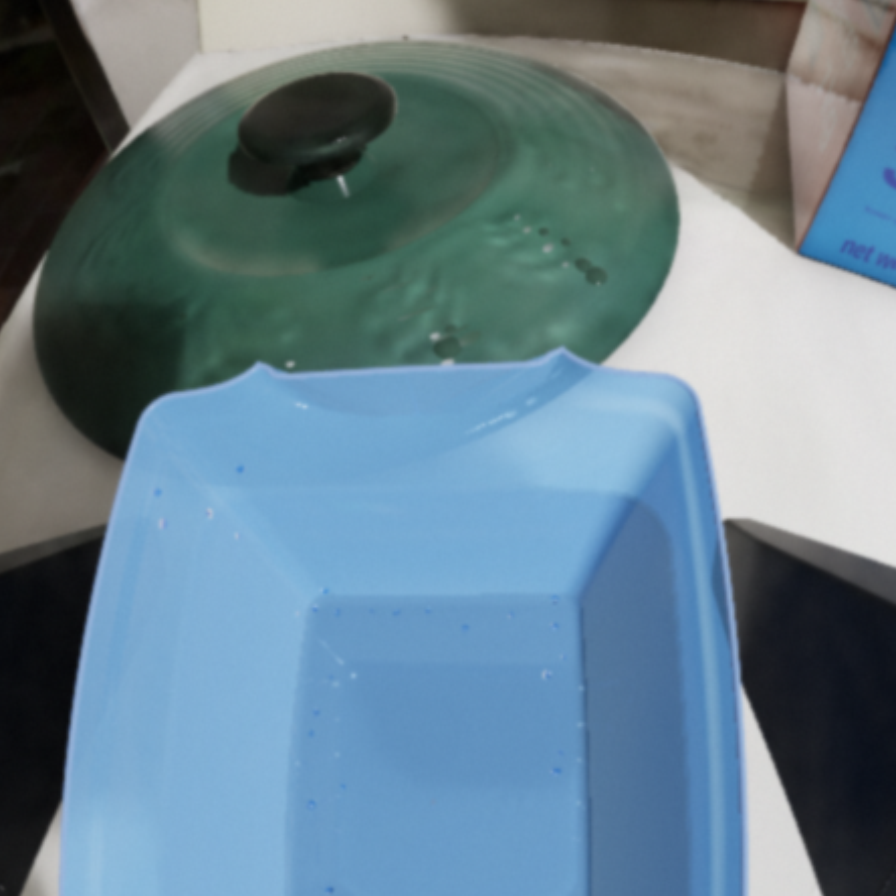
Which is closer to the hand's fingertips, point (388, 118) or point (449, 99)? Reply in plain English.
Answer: closer: point (388, 118)
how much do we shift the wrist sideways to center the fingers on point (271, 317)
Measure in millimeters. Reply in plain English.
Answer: It's 54 mm to the left.
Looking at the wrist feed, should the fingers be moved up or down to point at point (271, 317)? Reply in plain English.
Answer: Up in the wrist-cam view.
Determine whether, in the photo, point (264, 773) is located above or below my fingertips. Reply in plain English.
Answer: In the photo, point (264, 773) is below the fingertips.
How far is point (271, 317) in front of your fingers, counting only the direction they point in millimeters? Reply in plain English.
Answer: 94 mm in the pointing direction.
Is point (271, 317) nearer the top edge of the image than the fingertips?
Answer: Yes.
